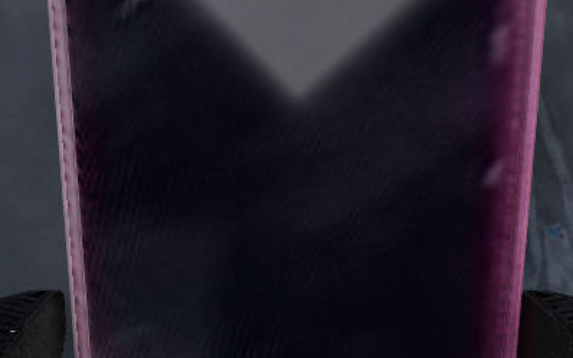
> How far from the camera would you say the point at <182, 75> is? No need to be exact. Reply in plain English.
Estimated at 18 cm.
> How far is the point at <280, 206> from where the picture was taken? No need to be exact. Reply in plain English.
Maybe 19 cm.
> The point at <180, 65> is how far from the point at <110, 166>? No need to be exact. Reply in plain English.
It comes to 2 cm.
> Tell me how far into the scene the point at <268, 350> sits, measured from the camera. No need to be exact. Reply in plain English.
I'd say 20 cm.
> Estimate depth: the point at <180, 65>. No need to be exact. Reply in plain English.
I'd estimate 18 cm.
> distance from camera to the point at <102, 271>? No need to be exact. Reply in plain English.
Maybe 19 cm.
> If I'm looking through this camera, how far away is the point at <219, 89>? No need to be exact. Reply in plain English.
Looks like 18 cm.
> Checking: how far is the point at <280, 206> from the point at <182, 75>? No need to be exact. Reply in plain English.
My estimate is 3 cm.
